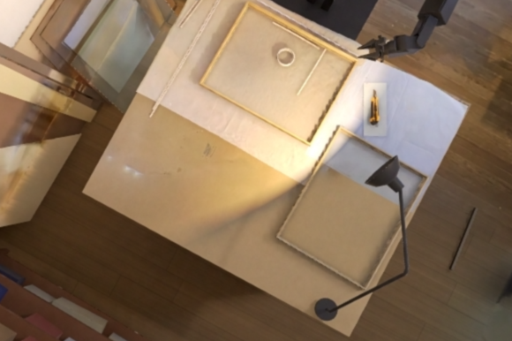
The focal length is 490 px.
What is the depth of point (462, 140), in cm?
309.2
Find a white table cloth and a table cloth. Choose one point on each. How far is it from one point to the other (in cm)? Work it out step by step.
White table cloth: pixel (438, 118), depth ≈ 225.7 cm
Table cloth: pixel (227, 11), depth ≈ 232.1 cm
Difference in the image plane ≈ 110.7 cm
Depth difference = 232.1 − 225.7 = 6.4 cm
Total distance = √(difference in the image plane² + depth difference²) = √(110.7² + 6.4²) = 110.9 cm
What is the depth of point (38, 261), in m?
3.075
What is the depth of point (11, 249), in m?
3.085
